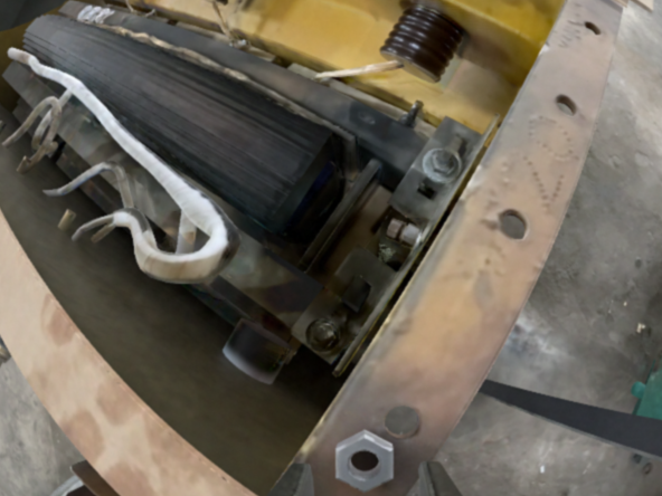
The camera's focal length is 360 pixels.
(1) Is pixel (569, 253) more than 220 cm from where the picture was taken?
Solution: no
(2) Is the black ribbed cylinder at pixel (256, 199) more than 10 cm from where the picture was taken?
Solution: yes
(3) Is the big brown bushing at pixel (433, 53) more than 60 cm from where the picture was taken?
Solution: no
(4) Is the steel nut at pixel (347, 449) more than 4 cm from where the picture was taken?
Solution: yes
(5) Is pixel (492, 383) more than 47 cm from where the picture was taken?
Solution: yes
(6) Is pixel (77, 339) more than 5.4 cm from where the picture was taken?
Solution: yes
